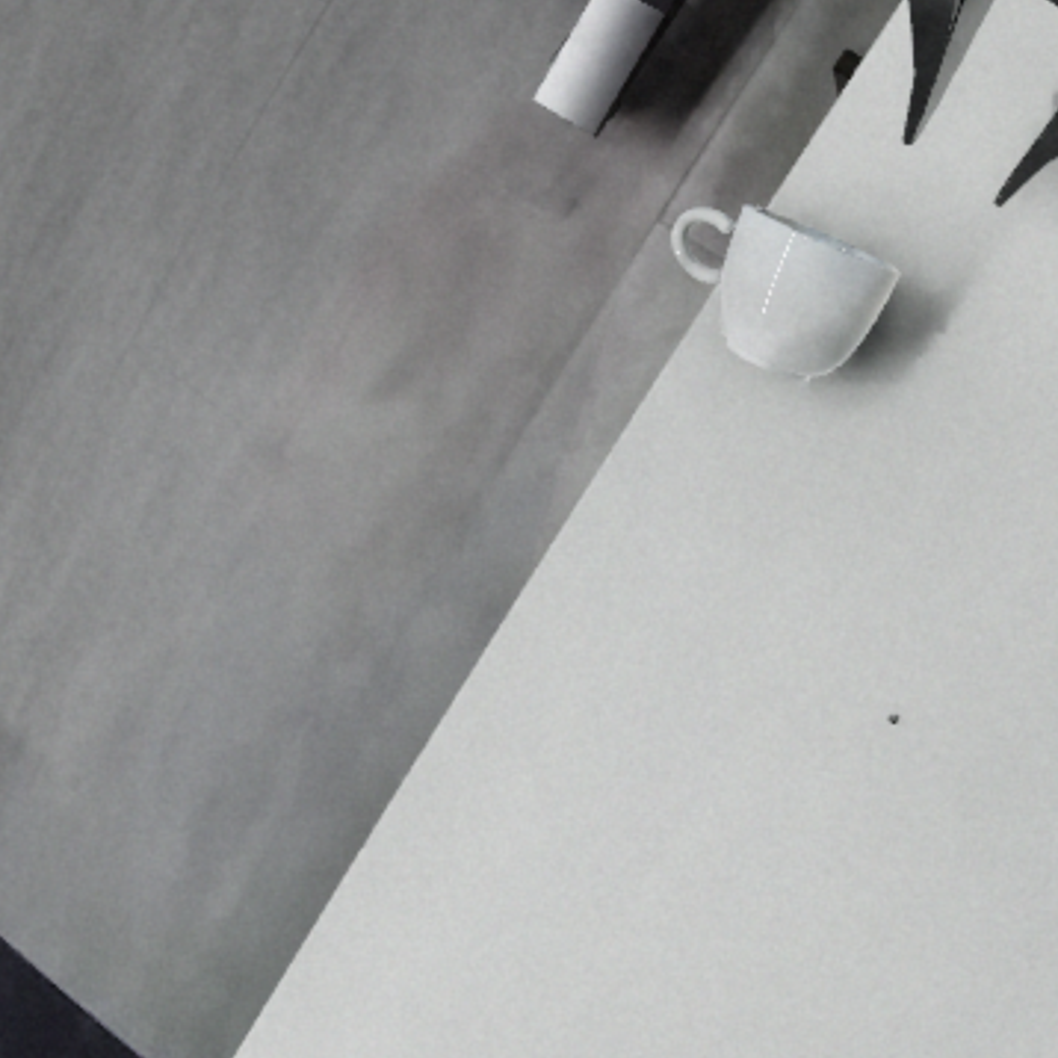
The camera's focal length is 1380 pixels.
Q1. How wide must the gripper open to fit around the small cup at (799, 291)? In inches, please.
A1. roughly 3.1 in

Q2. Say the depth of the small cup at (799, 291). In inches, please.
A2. The small cup at (799, 291) sits about 17.9 in away.

